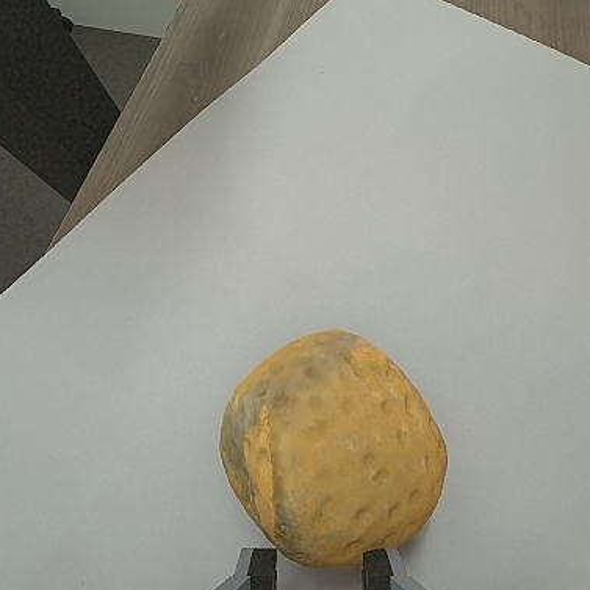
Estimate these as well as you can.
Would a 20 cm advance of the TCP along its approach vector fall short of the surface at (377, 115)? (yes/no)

No.

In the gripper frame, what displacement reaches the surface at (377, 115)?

Right: 5.8 cm, then up: 28.0 cm, then forward: 14.7 cm.

